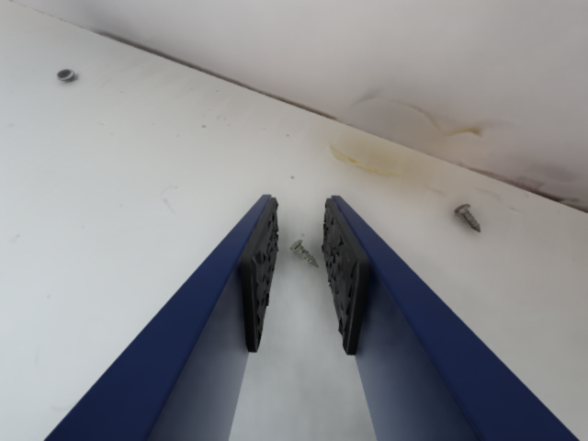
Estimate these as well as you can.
Estimate the distance from the camera to the small screw at (309,258). [cm] Return JSON.
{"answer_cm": 9}
For my depth test, please say which of point (464,211) and point (514,376) is the farther object. Return JSON.
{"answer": "point (464,211)"}
Please tell me the depth of point (207,387) as seen from the camera. [cm] Return JSON.
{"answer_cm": 3}
is the camera less than 4 cm away from point (415,333)
Return JSON.
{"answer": true}
closer one? point (480,231) / point (452,439)
Return JSON.
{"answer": "point (452,439)"}
is the camera less than 7.6 cm away from point (224,319)
Return JSON.
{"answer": true}
